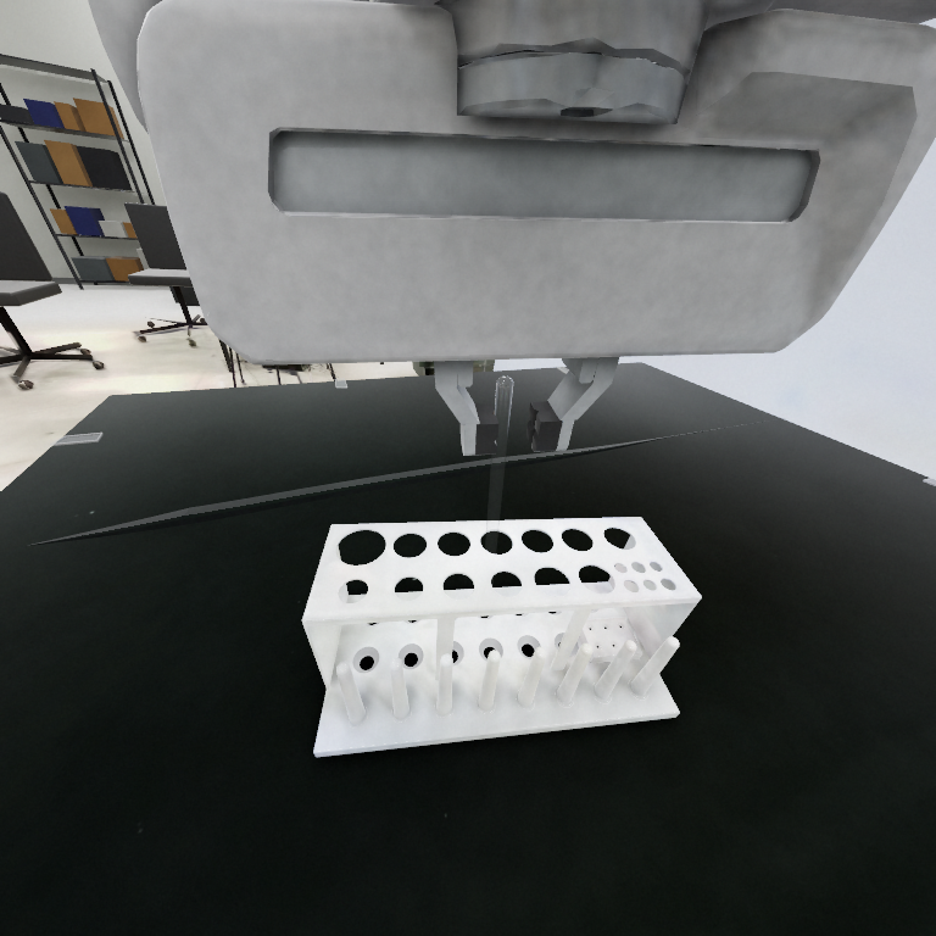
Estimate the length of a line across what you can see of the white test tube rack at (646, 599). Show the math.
Physical span ≈ 23.9 cm
Opposite edges: (309, 642), (692, 609)
Span in the image = √((692 − 309)² + (642 − 609)²) = 384 px
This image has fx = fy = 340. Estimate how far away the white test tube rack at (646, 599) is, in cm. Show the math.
Distance = focal length × physical span / span in the image = 340 × 23.9 / 384 = 21.2 cm
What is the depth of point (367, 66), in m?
0.071
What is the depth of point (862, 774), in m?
0.209
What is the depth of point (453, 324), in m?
0.104
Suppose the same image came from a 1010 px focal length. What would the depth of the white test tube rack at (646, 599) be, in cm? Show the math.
Distance = focal length × physical span / span in the image = 1010 × 23.9 / 384 = 62.9 cm
